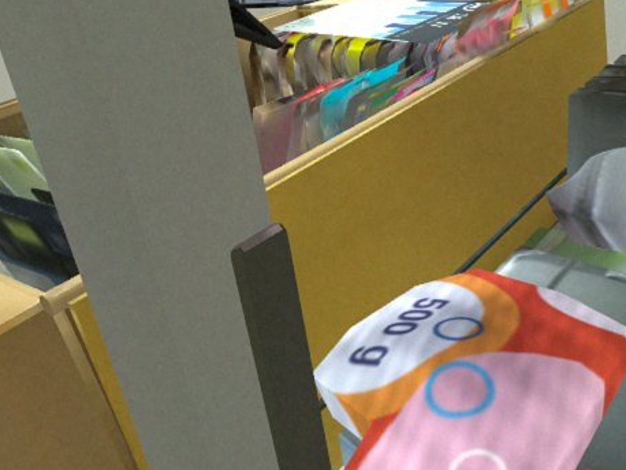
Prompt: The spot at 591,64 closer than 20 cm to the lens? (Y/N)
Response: N.

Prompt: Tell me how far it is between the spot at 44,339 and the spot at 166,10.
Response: 15.6 cm.

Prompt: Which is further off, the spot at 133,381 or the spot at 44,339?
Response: The spot at 44,339.

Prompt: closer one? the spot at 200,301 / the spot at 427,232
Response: The spot at 200,301.

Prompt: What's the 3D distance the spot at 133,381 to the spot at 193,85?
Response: 6.8 cm.

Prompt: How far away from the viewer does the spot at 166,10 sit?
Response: 11.9 cm.

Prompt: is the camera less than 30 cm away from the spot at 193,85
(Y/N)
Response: Y.

